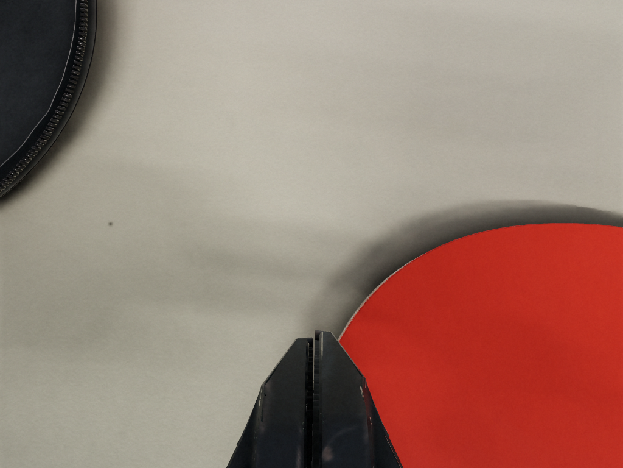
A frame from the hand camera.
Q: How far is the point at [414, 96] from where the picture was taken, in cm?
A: 16.7 centimeters
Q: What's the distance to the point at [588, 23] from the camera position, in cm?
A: 17.0 centimeters
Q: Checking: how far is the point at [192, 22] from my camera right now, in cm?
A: 17.3 centimeters
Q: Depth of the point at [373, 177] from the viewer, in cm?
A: 16.2 centimeters
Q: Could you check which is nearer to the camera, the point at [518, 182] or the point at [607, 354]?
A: the point at [607, 354]
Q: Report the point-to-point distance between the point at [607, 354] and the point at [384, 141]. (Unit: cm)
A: 10.2 centimeters
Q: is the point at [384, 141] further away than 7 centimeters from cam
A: yes
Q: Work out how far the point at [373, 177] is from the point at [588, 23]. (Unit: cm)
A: 10.6 centimeters
